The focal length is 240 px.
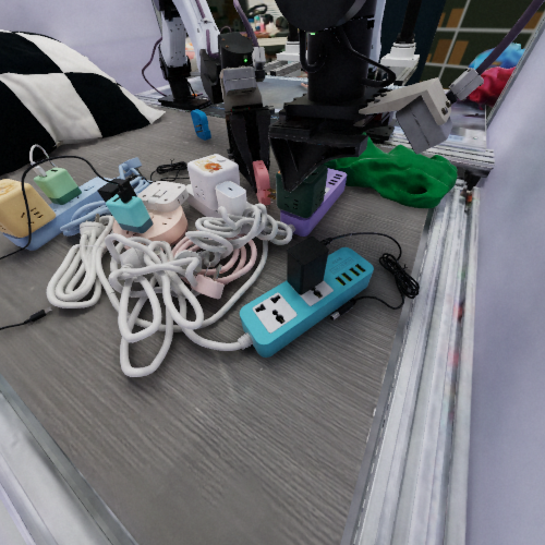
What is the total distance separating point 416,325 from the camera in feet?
0.92

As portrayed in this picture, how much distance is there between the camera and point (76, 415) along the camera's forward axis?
22.9 cm

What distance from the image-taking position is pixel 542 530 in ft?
0.52

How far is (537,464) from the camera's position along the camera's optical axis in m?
0.17

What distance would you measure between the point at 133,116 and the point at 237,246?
65.8cm

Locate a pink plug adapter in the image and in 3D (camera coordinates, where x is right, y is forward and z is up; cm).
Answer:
(265,182), at (-1.0, 36.2, 14.7)

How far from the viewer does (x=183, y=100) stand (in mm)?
764

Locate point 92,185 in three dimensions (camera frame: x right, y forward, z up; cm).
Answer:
(-32.5, 42.2, 16.3)

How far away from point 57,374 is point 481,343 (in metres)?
0.47

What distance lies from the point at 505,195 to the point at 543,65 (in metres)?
0.29

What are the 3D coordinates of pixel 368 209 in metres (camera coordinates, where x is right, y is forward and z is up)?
(0.164, 0.390, 0.112)

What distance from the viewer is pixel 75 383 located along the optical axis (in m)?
0.25

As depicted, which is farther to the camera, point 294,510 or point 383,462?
point 383,462

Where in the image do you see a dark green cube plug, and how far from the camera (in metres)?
(304, 203), 0.311 metres

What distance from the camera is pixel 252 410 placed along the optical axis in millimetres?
224

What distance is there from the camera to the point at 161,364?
253 mm

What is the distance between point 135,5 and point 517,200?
4.368 ft

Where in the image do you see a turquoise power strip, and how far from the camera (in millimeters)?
(283, 318), 241 millimeters

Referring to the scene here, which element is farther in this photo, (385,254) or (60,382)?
(385,254)

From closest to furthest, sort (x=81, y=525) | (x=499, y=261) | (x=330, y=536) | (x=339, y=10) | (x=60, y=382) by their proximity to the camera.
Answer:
1. (x=339, y=10)
2. (x=330, y=536)
3. (x=81, y=525)
4. (x=60, y=382)
5. (x=499, y=261)
